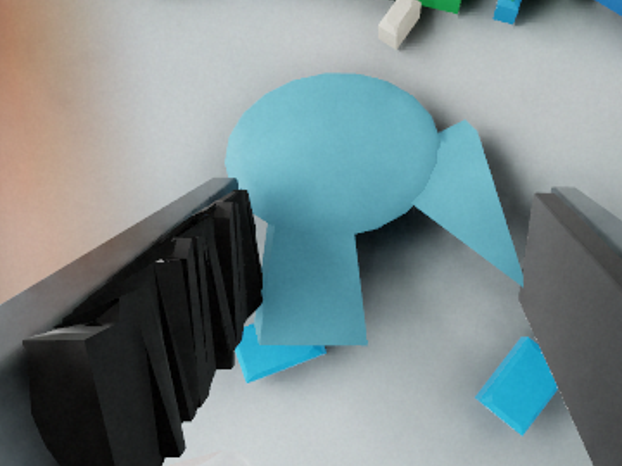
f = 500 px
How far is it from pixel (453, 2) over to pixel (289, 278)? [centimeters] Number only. 6.1
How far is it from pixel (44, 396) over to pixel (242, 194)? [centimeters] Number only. 4.2
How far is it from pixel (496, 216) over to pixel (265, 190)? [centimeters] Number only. 3.9
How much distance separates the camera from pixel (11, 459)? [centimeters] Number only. 3.6
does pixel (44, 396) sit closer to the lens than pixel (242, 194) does Yep
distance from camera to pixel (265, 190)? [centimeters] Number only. 8.8
